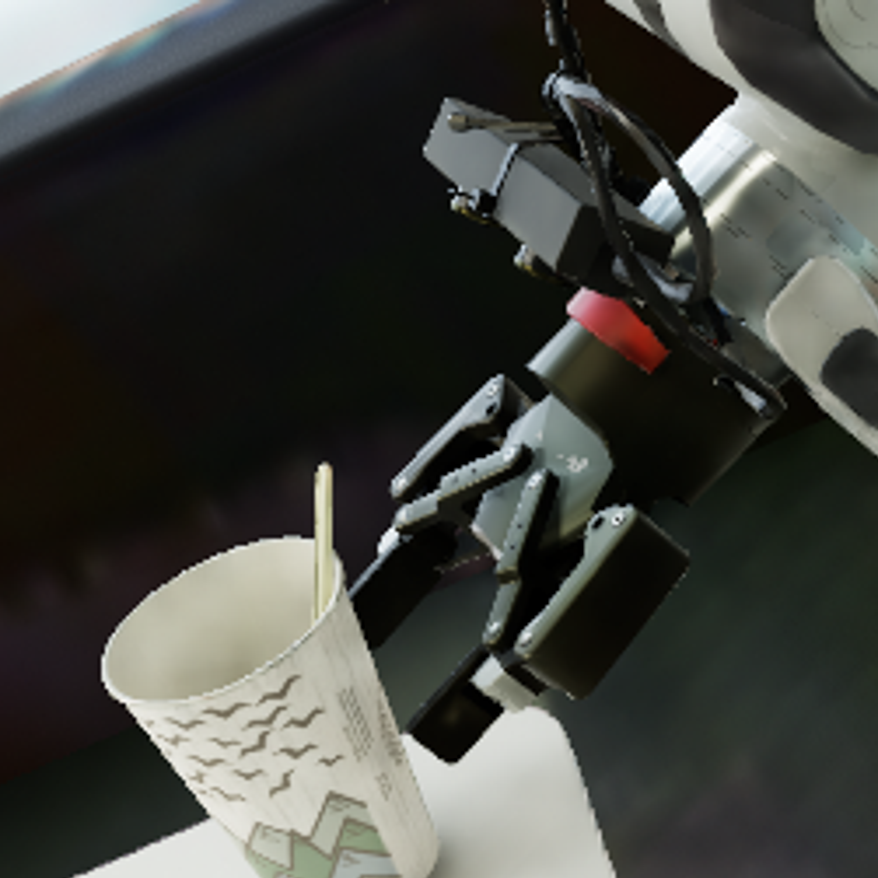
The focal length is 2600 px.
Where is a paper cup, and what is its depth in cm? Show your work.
Pixel: (320, 732)
Opposite edges: (183, 573), (425, 877)
Size in pixels = √((425 - 183)² + (877 - 573)²) = 389 px
True size ≈ 13.3 cm
Distance = focal length × true size / size in pixels = 2600 × 13.3 / 389 = 88.9 cm
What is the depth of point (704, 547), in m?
1.476
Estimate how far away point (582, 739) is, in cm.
137.4
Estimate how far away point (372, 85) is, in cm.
145.3
